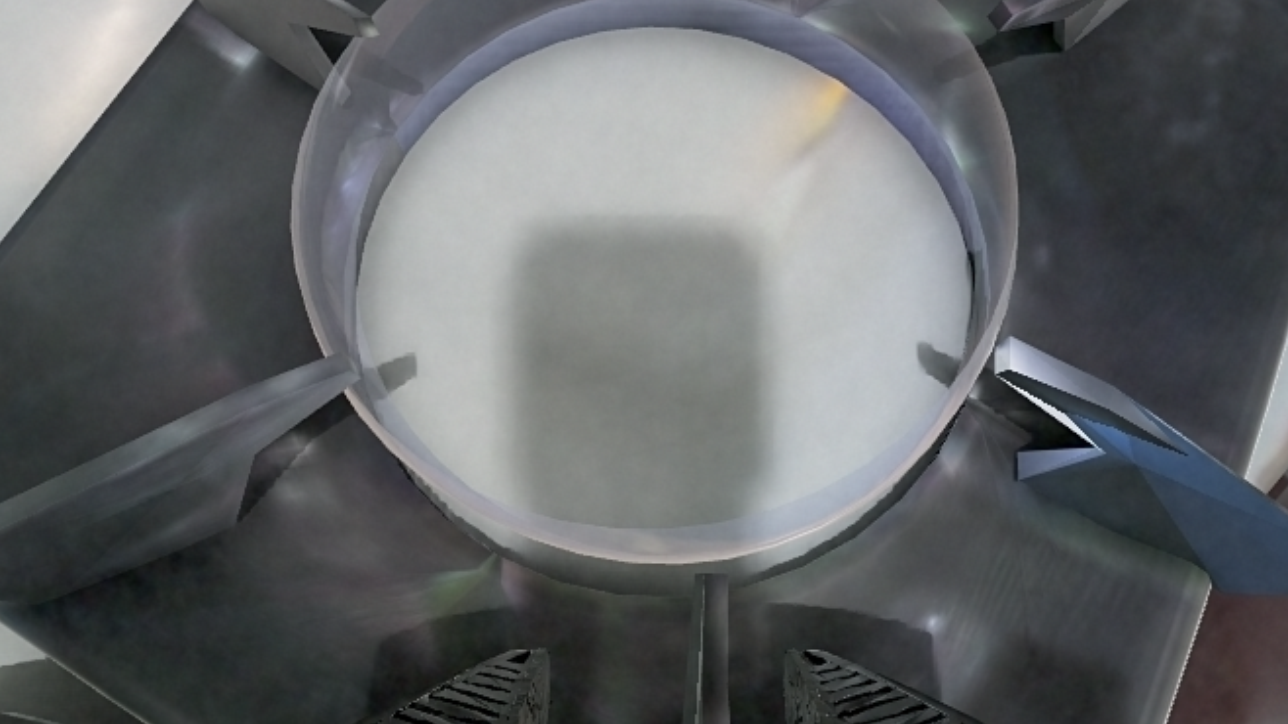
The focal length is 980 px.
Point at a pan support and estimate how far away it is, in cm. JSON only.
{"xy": [188, 517], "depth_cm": 16.4}
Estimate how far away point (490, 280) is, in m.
0.207
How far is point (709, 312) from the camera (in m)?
0.204
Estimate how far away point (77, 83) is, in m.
0.223
